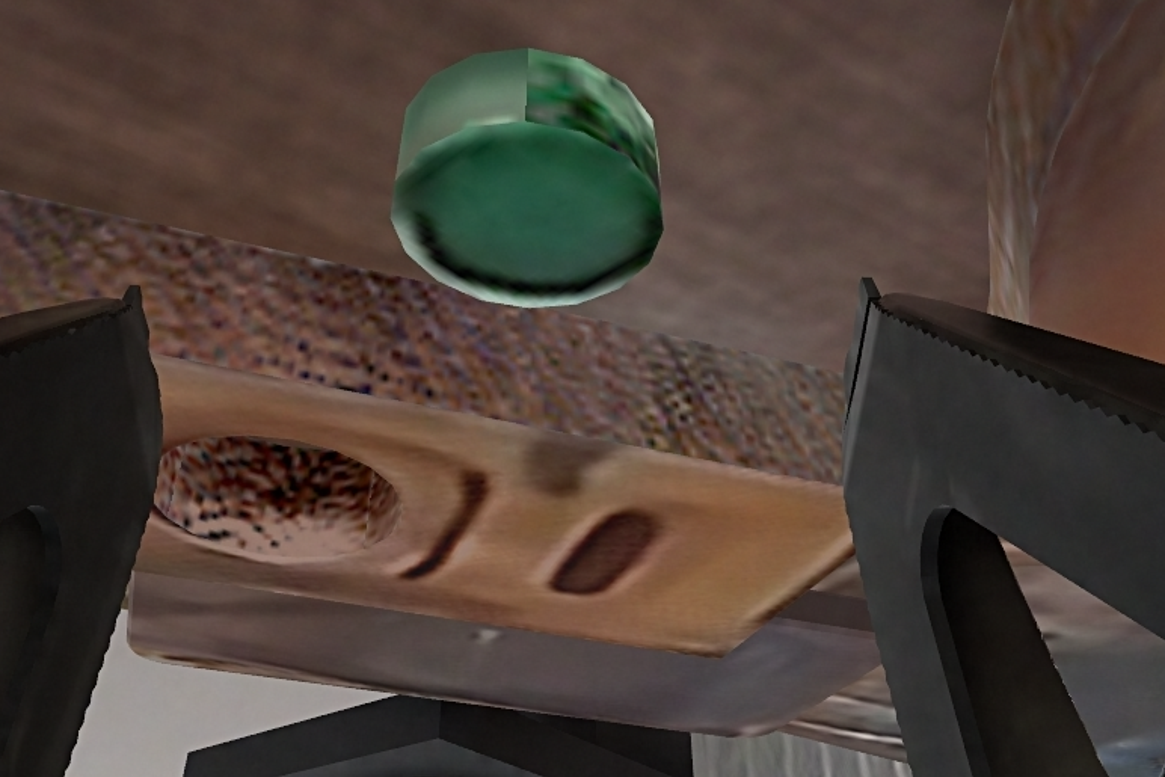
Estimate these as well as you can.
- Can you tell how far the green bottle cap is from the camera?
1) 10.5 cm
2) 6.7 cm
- 1
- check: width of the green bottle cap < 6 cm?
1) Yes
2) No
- 1
